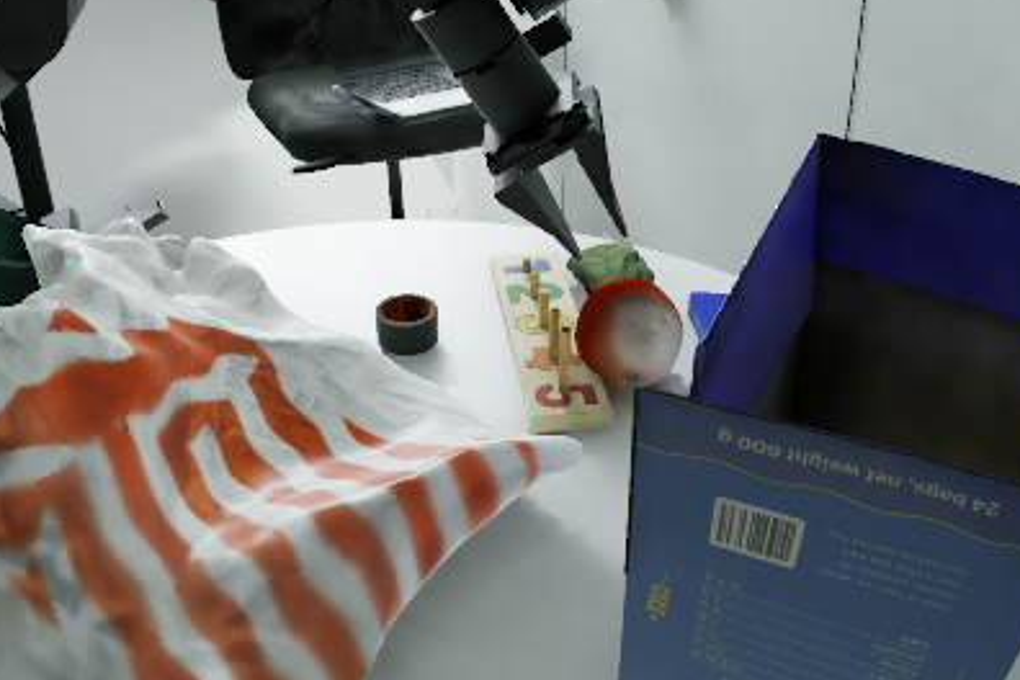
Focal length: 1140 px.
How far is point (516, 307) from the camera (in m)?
0.85
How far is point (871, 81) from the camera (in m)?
1.12
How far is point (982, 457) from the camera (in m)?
0.61
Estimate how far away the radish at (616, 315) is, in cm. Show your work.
Physical span ≈ 6.9 cm
Endpoints: (577, 319), (677, 309)
Span in pixels = √((677 − 577)² + (319 − 309)²) = 100 px
Distance = focal length × physical span / span in pixels = 1140 × 6.9 / 100 = 78.7 cm
